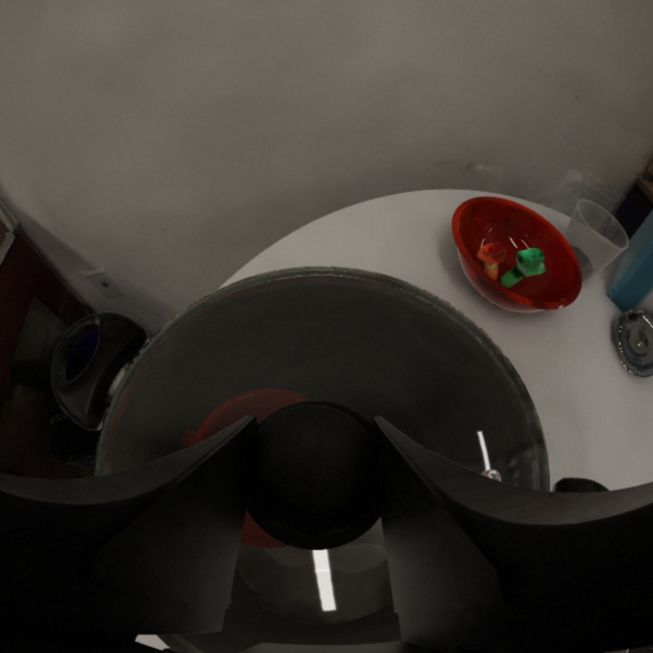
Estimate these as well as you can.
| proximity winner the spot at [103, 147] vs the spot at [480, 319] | the spot at [480, 319] |
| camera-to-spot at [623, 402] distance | 25.5 cm |
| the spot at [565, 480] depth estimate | 13.6 cm |
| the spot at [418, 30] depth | 34.0 cm |
